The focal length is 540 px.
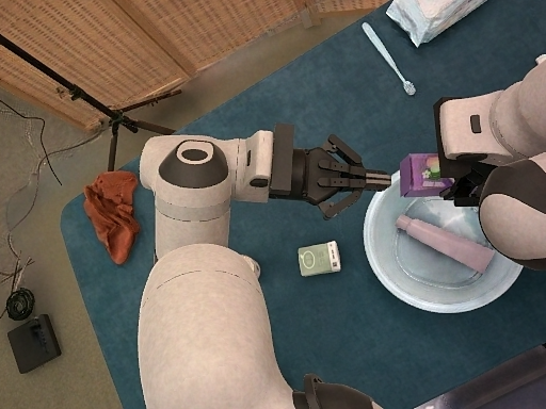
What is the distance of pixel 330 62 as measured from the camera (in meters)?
1.106

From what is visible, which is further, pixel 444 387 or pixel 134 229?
pixel 134 229

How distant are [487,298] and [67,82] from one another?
1321 millimetres

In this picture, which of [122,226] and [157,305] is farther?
[122,226]

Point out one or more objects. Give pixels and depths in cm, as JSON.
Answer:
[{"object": "black box", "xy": [38, 331], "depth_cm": 204.9}, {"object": "green soap box", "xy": [311, 265], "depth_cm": 100.3}, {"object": "black pole", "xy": [80, 94], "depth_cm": 165.9}, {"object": "toothbrush", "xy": [373, 37], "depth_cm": 108.1}, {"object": "orange-brown cloth", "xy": [114, 231], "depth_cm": 114.3}, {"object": "tube", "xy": [423, 232], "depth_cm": 95.2}]

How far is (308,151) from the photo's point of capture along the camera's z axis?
78.1 cm

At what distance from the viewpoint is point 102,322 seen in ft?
3.702

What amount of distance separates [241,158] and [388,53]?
48.5 centimetres

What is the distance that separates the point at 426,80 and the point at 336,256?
0.379 meters

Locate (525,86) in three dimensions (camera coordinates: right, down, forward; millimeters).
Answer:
(246, -115, 530)

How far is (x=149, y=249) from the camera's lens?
1.133 m

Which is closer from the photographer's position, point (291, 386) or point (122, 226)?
point (291, 386)

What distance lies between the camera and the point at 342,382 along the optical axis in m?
0.968

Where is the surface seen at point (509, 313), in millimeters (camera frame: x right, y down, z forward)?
(397, 184, 915)

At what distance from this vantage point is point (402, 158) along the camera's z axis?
1.022 m

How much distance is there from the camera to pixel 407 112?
103.8 centimetres

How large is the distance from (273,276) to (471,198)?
0.458 metres

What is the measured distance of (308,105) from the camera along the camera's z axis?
1099mm
